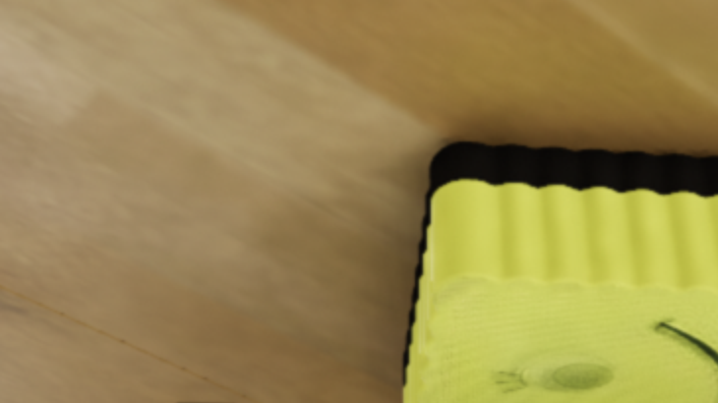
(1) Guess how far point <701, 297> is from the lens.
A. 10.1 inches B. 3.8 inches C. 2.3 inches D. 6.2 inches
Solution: D
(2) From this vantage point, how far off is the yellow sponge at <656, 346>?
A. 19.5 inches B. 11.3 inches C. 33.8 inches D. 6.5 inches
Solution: D
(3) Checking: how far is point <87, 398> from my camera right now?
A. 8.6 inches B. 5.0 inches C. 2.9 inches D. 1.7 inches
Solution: A
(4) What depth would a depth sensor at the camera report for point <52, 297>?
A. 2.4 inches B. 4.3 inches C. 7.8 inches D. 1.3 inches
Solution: C
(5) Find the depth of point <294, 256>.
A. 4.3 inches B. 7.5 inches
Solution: B
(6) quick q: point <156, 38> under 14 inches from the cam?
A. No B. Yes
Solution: B
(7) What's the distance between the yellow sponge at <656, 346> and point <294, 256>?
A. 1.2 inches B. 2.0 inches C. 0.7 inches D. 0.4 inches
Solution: B
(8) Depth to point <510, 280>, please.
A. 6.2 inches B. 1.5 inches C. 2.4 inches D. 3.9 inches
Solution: A
